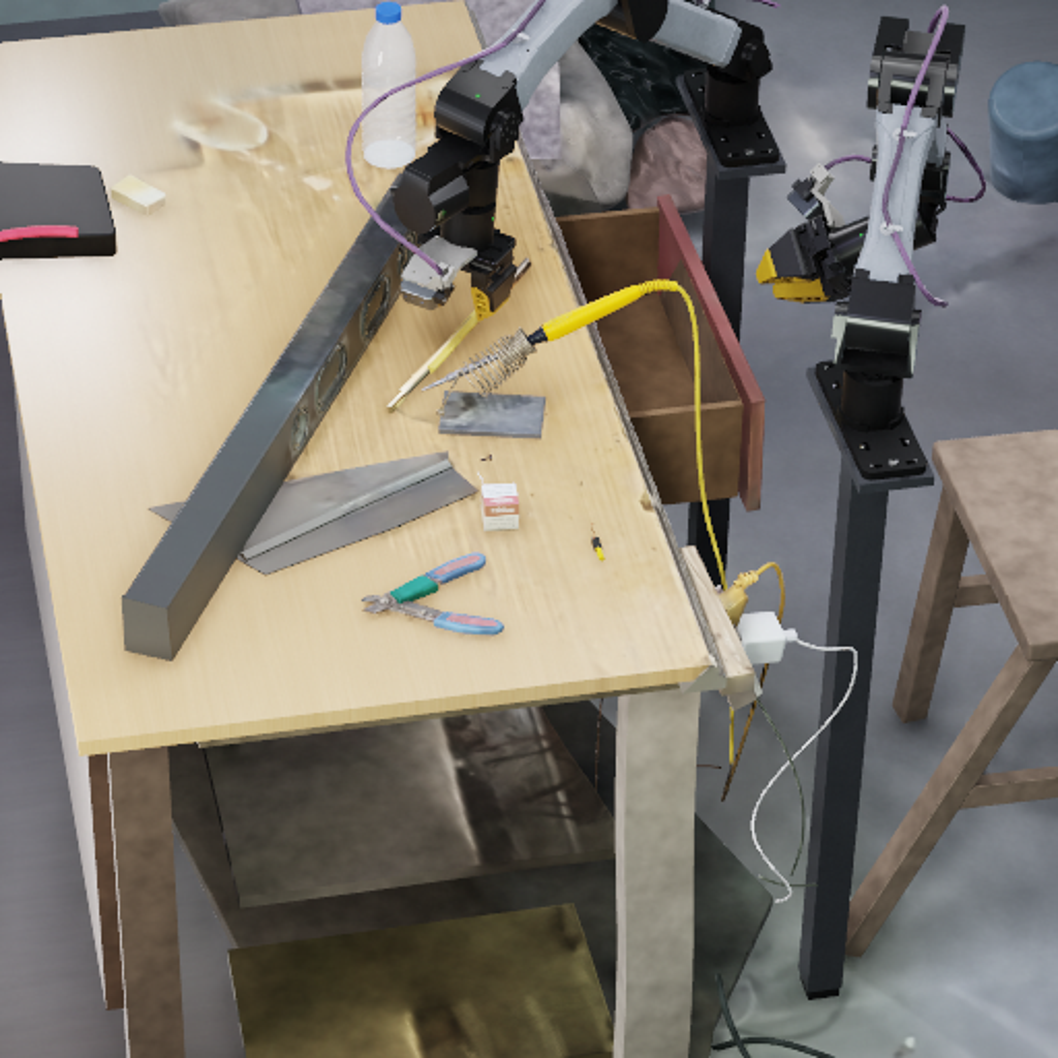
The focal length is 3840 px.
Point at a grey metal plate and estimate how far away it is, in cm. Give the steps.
Location: (430, 480)
Endpoints: (250, 538), (451, 464)
Span in pixels = √((451 − 250)² + (538 − 464)²) = 214 px
True span ≈ 23.3 cm
Distance from the camera = focal length × true span ÷ span in pixels = 3840 × 23.3 ÷ 214 = 418.1 cm
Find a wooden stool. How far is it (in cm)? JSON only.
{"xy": [982, 507], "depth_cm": 456.2}
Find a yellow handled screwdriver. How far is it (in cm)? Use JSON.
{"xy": [422, 375], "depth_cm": 410.8}
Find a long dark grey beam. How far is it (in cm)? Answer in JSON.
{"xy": [178, 558], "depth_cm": 375.7}
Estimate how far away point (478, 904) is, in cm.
463.4
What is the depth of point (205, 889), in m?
4.66
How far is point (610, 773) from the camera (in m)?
4.82
